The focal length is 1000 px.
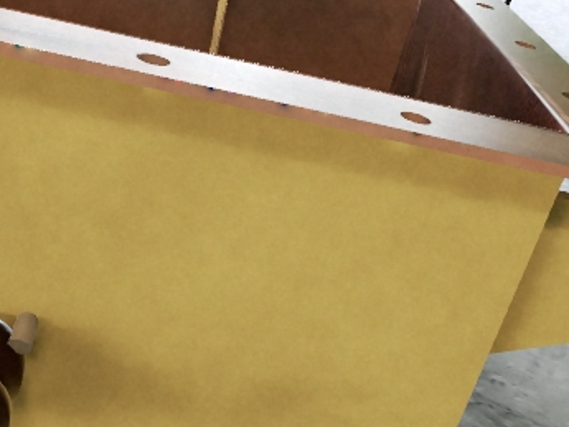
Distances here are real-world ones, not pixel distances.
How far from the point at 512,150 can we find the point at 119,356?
0.194 metres

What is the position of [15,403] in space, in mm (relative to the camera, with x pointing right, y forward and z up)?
(-119, 449, -84)

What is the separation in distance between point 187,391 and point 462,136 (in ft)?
0.583

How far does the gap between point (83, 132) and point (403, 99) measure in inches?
4.84

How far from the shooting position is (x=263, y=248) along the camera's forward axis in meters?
0.416

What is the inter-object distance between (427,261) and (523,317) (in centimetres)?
6.6

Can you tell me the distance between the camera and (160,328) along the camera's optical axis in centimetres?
43.4

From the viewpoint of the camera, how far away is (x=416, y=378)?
455mm

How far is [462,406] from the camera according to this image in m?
0.465

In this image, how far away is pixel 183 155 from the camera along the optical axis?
15.48 inches

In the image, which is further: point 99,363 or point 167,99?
point 99,363

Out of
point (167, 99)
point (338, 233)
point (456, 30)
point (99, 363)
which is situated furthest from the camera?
point (456, 30)

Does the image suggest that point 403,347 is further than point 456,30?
No

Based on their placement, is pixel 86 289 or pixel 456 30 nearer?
pixel 86 289

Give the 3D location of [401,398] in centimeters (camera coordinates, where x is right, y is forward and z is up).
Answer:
(5.4, 46.0, -8.5)

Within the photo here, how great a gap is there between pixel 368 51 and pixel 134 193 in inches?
12.95

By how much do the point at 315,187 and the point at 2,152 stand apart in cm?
12.2

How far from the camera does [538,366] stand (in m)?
1.780

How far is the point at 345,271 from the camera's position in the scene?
0.424 metres

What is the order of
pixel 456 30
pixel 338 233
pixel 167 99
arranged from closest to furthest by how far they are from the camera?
1. pixel 167 99
2. pixel 338 233
3. pixel 456 30

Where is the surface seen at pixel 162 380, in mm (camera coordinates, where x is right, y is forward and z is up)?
(-54, 448, -74)

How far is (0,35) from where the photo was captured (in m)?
0.335

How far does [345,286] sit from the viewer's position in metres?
0.428
